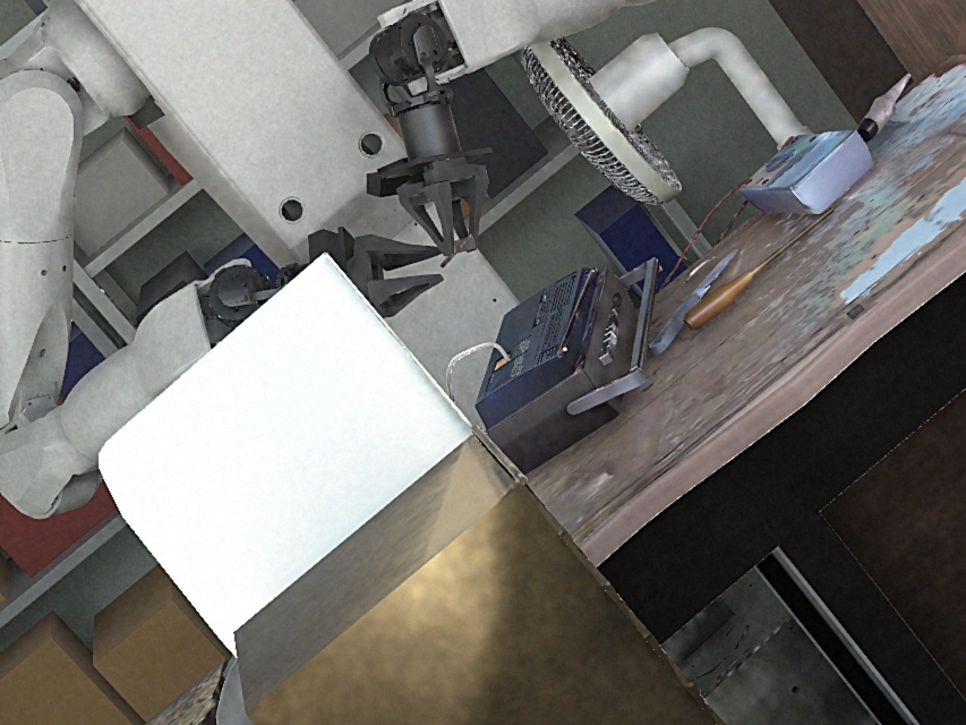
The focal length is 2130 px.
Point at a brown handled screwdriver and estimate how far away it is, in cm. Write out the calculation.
Location: (719, 300)
Opposite edges: (687, 326), (830, 207)
Span in the image = sqrt((830 - 687)^2 + (326 - 207)^2) = 186 px
True span: about 19.3 cm
Depth = focal length * true span / span in the image = 2130 * 19.3 / 186 = 221.0 cm
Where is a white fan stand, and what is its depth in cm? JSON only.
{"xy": [750, 88], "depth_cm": 274.8}
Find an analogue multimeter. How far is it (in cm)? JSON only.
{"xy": [832, 156], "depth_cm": 215.3}
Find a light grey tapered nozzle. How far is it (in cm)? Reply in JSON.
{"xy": [873, 118], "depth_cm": 223.6}
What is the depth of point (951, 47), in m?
2.455
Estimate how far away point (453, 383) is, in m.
2.584
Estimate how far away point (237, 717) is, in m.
1.927
